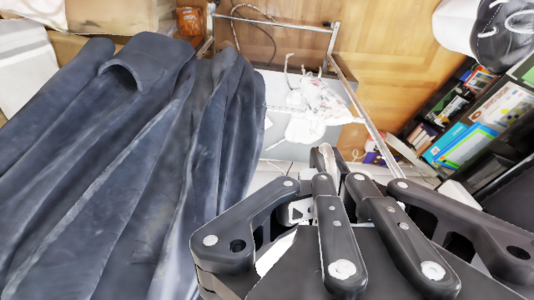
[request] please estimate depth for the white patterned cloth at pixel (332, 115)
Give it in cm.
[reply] Around 86.4 centimeters.
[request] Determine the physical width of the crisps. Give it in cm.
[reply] I'd say 13.3 centimeters.
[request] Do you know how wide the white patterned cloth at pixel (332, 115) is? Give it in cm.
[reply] 20.2 centimeters wide.
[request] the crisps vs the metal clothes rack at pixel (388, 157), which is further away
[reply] The crisps is the more distant one.
